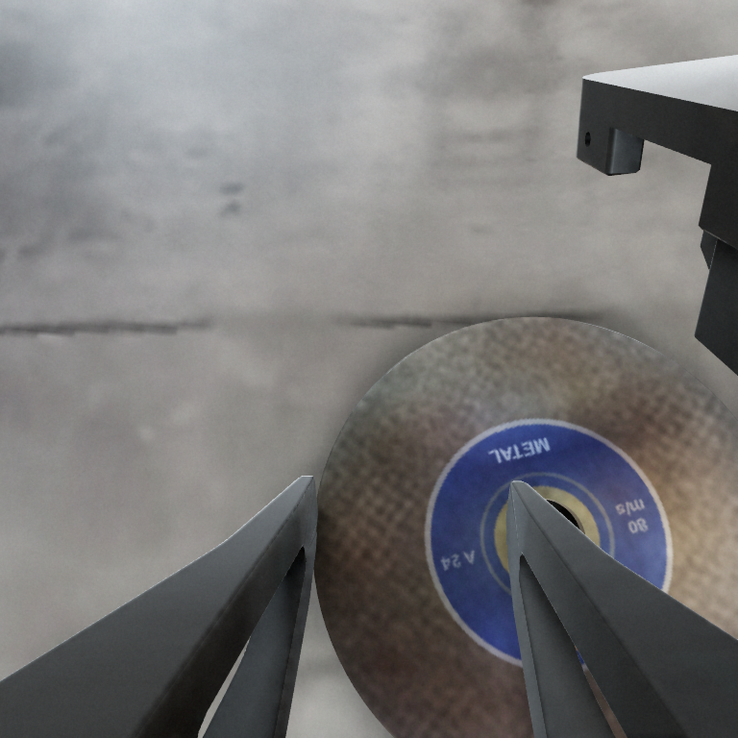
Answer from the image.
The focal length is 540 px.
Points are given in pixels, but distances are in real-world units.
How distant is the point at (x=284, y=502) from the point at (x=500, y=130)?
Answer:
129 mm.
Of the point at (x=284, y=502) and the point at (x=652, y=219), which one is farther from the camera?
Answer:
The point at (x=652, y=219).
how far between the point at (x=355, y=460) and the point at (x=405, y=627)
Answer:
36 mm.
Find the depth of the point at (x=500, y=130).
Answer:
163 mm.
